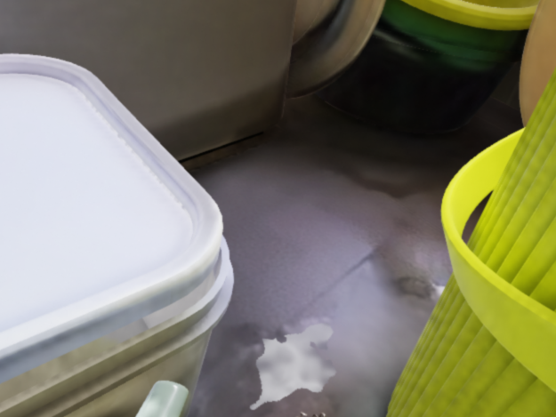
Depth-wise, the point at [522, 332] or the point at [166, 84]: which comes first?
The point at [522, 332].
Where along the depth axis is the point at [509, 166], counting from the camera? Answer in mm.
152 mm.
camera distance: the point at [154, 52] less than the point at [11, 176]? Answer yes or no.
No.
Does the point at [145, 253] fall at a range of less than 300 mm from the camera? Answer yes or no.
Yes.
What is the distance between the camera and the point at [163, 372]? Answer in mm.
172 mm.
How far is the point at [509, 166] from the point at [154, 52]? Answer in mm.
278 mm.
